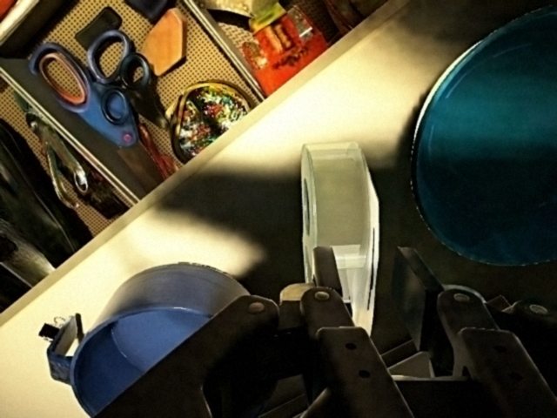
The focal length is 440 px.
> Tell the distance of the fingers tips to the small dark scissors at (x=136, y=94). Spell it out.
Twenty-nine centimetres.
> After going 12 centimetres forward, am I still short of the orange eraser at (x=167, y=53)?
Yes.
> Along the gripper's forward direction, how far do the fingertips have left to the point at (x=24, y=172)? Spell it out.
Twenty-three centimetres.
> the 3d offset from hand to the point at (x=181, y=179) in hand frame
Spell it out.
Left by nine centimetres, up by two centimetres, forward by eight centimetres.
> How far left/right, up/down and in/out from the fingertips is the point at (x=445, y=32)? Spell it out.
Right by five centimetres, up by nine centimetres, forward by seven centimetres.
